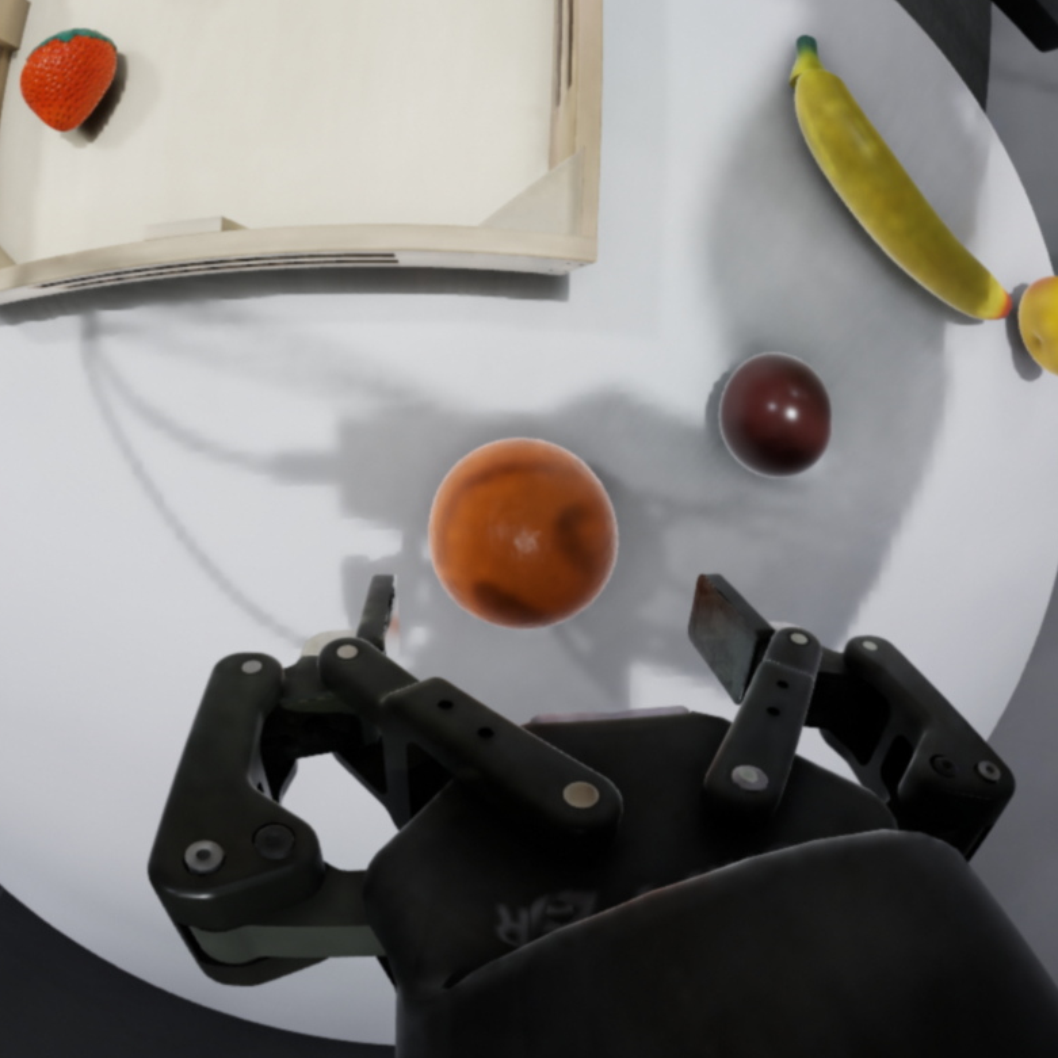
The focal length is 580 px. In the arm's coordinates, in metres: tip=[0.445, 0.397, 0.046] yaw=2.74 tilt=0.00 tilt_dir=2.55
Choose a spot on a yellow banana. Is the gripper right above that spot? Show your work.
Yellow banana: pixel (870, 164)
Spot straight below the gripper: (537, 564)
Gap right in the image ≈ 0.147 m
Gap up in the image ≈ 0.165 m
Image right, in the arm's axes = (cos(yaw), sin(yaw)) = (cos(2.74), sin(2.74)) = (-0.920, 0.391)
Image up, in the arm's axes = (-sin(yaw), cos(yaw)) = (-0.391, -0.920)
Move = gap right × image right + gap up × image up = 0.147 × (-0.920, 0.391) + 0.165 × (-0.391, -0.920) = (-0.200, -0.094) m
New position = tip + move = (0.445, 0.397) + (-0.200, -0.094) = (0.245, 0.303) m
Distance to move = √((-0.200)² + (-0.094)²) = 0.221 m
Lined up (within 0.02 m)? 0.221 ≥ 0.02, so no
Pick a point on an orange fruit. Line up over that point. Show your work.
Orange fruit: pixel (535, 518)
Spot straight below the gripper: (537, 564)
Gap right in the image ≈ 0.000 m
Gap up in the image ≈ 0.014 m
Image right, in the arm's axes = (cos(yaw), sin(yaw)) = (cos(2.74), sin(2.74)) = (-0.920, 0.391)
Image up, in the arm's axes = (-sin(yaw), cos(yaw)) = (-0.391, -0.920)
Move = gap right × image right + gap up × image up = 0.000 × (-0.920, 0.391) + 0.014 × (-0.391, -0.920) = (-0.005, -0.013) m
New position = tip + move = (0.445, 0.397) + (-0.005, -0.013) = (0.440, 0.384) m
Distance to move = √((-0.005)² + (-0.013)²) = 0.014 m
Lined up already (within 0.02 m)? 0.014 < 0.02, so yes
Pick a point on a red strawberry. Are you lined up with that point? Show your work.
Red strawberry: pixel (65, 56)
Spot straight below the gripper: (537, 564)
Gap right in the image ≈ -0.185 m
Gap up in the image ≈ 0.200 m
Image right, in the arm's axes = (cos(yaw), sin(yaw)) = (cos(2.74), sin(2.74)) = (-0.920, 0.391)
Image up, in the arm's axes = (-sin(yaw), cos(yaw)) = (-0.391, -0.920)
Move = gap right × image right + gap up × image up = -0.185 × (-0.920, 0.391) + 0.200 × (-0.391, -0.920) = (0.092, -0.256) m
New position = tip + move = (0.445, 0.397) + (0.092, -0.256) = (0.537, 0.141) m
Distance to move = √(0.092² + (-0.256)²) = 0.272 m
Lined up (within 0.02 m)? 0.272 ≥ 0.02, so no
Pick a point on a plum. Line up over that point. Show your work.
Plum: pixel (757, 394)
Spot straight below the gripper: (537, 564)
Gap right in the image ≈ 0.092 m
Gap up in the image ≈ 0.055 m
Image right, in the arm's axes = (cos(yaw), sin(yaw)) = (cos(2.74), sin(2.74)) = (-0.920, 0.391)
Image up, in the arm's axes = (-sin(yaw), cos(yaw)) = (-0.391, -0.920)
Move = gap right × image right + gap up × image up = 0.092 × (-0.920, 0.391) + 0.055 × (-0.391, -0.920) = (-0.106, -0.015) m
New position = tip + move = (0.445, 0.397) + (-0.106, -0.015) = (0.339, 0.382) m
Distance to move = √((-0.106)² + (-0.015)²) = 0.107 m
Lined up already (within 0.02 m)? 0.107 ≥ 0.02, so no
